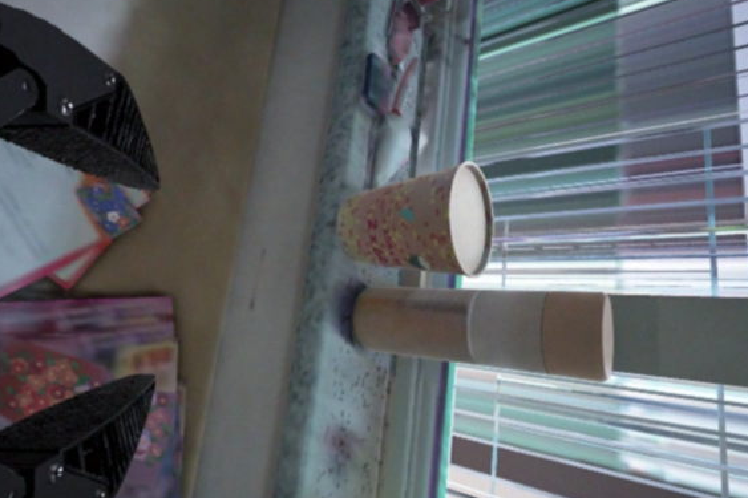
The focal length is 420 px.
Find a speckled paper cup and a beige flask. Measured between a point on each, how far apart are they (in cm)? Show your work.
Speckled paper cup: pixel (440, 229), depth ~ 31.2 cm
Beige flask: pixel (506, 341), depth ~ 31.0 cm
Gap across the image ~ 9.6 cm
Depth gap = 31.2 - 31.0 = 0.2 cm
Straight-line distance = sqrt(gap across the image**2 + depth gap**2) = sqrt(9.6**2 + 0.2**2) = 9.6 cm
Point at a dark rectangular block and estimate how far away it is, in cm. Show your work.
Pixel: (379, 90)
Opposite edges: (373, 116), (377, 55)
Size in pixels = sqrt((377 - 373)**2 + (116 - 55)**2) = 61 px
Physical size ~ 6.1 cm
Distance from the camera = focal length * physical size / size in pixels = 420 * 6.1 / 61 = 42.0 cm
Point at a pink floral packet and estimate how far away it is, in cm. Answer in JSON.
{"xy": [40, 307], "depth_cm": 34.9}
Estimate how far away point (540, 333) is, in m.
0.30
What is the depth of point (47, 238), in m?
0.35
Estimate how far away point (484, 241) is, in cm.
37.4
